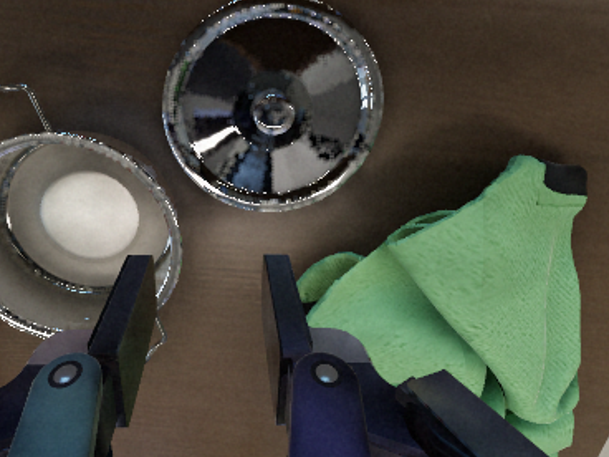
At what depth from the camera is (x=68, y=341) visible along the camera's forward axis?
3.08 inches

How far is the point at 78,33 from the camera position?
0.13 m

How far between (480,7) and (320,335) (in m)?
0.15

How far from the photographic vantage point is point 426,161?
18.9cm

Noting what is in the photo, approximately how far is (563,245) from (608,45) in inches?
3.55

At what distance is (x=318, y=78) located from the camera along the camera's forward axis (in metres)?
0.16

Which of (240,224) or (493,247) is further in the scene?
(240,224)

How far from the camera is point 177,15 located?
133mm

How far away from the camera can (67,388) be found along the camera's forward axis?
0.210 ft

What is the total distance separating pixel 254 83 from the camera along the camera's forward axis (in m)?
0.15

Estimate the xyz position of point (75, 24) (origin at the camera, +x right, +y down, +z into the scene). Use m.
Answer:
(-0.098, -0.087, 0.125)

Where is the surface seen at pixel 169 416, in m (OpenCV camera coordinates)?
(-0.087, 0.106, 0.237)

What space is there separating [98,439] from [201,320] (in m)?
0.14

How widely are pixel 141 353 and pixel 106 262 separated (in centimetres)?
10.5

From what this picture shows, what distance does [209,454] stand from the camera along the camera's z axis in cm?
25.7
